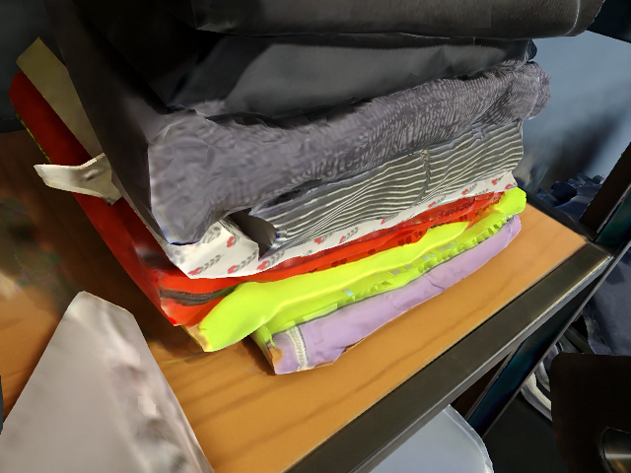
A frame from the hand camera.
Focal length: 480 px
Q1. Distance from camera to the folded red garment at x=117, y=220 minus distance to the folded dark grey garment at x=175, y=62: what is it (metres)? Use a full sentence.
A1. The extra depth of the folded red garment at x=117, y=220 over the folded dark grey garment at x=175, y=62 is 0.068 meters.

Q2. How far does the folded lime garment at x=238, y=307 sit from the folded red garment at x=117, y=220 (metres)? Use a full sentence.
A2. The straight-line distance between the folded red garment at x=117, y=220 and the folded lime garment at x=238, y=307 is 0.069 meters.

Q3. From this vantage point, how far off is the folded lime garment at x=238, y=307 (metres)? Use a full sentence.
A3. Looking through the camera, the folded lime garment at x=238, y=307 is about 0.212 meters away.

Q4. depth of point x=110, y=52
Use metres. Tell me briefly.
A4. The camera is separated from point x=110, y=52 by 0.187 meters.

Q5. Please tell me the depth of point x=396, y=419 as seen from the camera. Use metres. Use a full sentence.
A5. The estimated depth of point x=396, y=419 from the camera is 0.218 meters.

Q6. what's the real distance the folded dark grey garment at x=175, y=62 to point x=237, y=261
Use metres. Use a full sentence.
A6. The distance separating the folded dark grey garment at x=175, y=62 and point x=237, y=261 is roughly 0.082 meters.

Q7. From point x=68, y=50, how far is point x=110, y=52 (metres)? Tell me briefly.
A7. Point x=68, y=50 and point x=110, y=52 are 0.050 meters apart.

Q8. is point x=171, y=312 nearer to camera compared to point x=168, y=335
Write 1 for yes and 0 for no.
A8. 1

